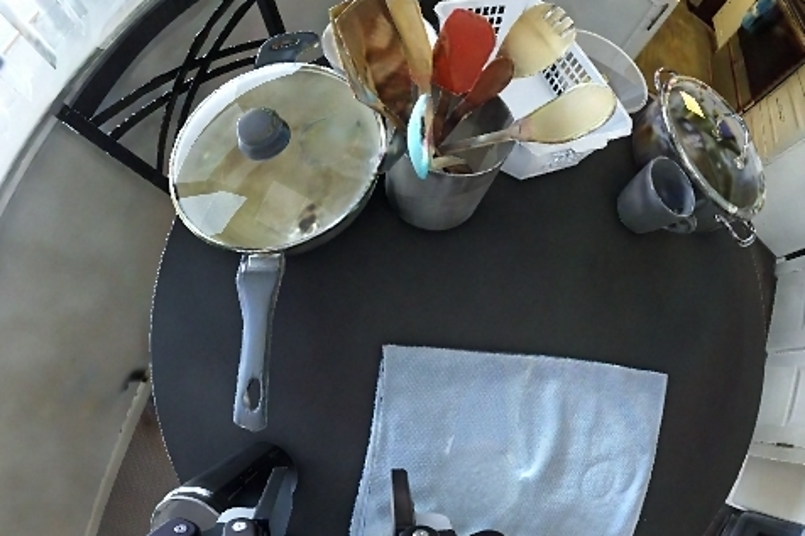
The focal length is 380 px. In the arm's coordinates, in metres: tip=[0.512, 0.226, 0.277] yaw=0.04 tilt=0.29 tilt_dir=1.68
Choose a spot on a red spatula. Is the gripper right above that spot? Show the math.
Red spatula: pixel (455, 49)
Where the gripper would land: (365, 404)
Error right in the image ≈ 0.093 m
Error up in the image ≈ 0.345 m
Image right, in the arm's axes = (cos(yaw), sin(yaw)) = (cos(0.04), sin(0.04)) = (0.999, 0.040)
Image up, in the arm's axes = (-sin(yaw), cos(yaw)) = (-0.040, 0.999)
Move = error right × image right + error up × image up = 0.093 × (0.999, 0.040) + 0.345 × (-0.040, 0.999) = (0.079, 0.348) m
New position = tip + move = (0.512, 0.226) + (0.079, 0.348) = (0.591, 0.574) m
Distance to move = √(0.079² + 0.348²) = 0.357 m
Lined up (within 0.02 m)? 0.357 ≥ 0.02, so no
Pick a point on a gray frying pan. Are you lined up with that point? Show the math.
Gray frying pan: pixel (252, 269)
Where the gripper would land: (365, 404)
Error right in the image ≈ -0.123 m
Error up in the image ≈ 0.151 m
Image right, in the arm's axes = (cos(yaw), sin(yaw)) = (cos(0.04), sin(0.04)) = (0.999, 0.040)
Image up, in the arm's axes = (-sin(yaw), cos(yaw)) = (-0.040, 0.999)
Move = error right × image right + error up × image up = -0.123 × (0.999, 0.040) + 0.151 × (-0.040, 0.999) = (-0.129, 0.146) m
New position = tip + move = (0.512, 0.226) + (-0.129, 0.146) = (0.383, 0.372) m
Distance to move = √((-0.129)² + 0.146²) = 0.195 m
Lined up (within 0.02 m)? 0.195 ≥ 0.02, so no
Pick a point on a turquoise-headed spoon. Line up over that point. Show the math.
Turquoise-headed spoon: pixel (420, 141)
Where the gripper would land: (365, 404)
Error right in the image ≈ 0.040 m
Error up in the image ≈ 0.179 m
Image right, in the arm's axes = (cos(yaw), sin(yaw)) = (cos(0.04), sin(0.04)) = (0.999, 0.040)
Image up, in the arm's axes = (-sin(yaw), cos(yaw)) = (-0.040, 0.999)
Move = error right × image right + error up × image up = 0.040 × (0.999, 0.040) + 0.179 × (-0.040, 0.999) = (0.033, 0.180) m
New position = tip + move = (0.512, 0.226) + (0.033, 0.180) = (0.545, 0.406) m
Distance to move = √(0.033² + 0.180²) = 0.183 m
Lined up before moving (within 0.02 m)? 0.183 ≥ 0.02, so no
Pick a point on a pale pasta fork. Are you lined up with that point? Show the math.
Pale pasta fork: pixel (530, 31)
Where the gripper would land: (365, 404)
Error right in the image ≈ 0.162 m
Error up in the image ≈ 0.349 m
Image right, in the arm's axes = (cos(yaw), sin(yaw)) = (cos(0.04), sin(0.04)) = (0.999, 0.040)
Image up, in the arm's axes = (-sin(yaw), cos(yaw)) = (-0.040, 0.999)
Move = error right × image right + error up × image up = 0.162 × (0.999, 0.040) + 0.349 × (-0.040, 0.999) = (0.148, 0.355) m
New position = tip + move = (0.512, 0.226) + (0.148, 0.355) = (0.660, 0.581) m
Distance to move = √(0.148² + 0.355²) = 0.385 m
Lined up (within 0.02 m)? 0.385 ≥ 0.02, so no
